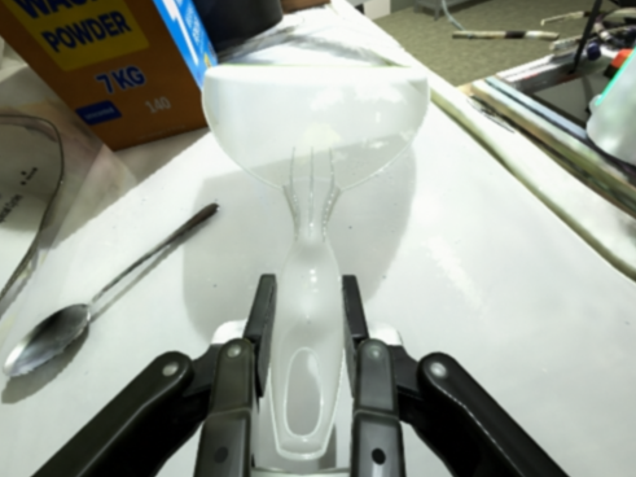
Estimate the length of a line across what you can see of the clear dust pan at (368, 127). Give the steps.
Physical size: about 17.6 cm
Opposite edges: (312, 459), (316, 64)
Size in pixels = sqrt((316 - 312)^2 + (459 - 64)^2) = 395 px
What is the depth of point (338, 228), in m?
0.23
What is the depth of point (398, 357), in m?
0.10
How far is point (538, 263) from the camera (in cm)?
18.3
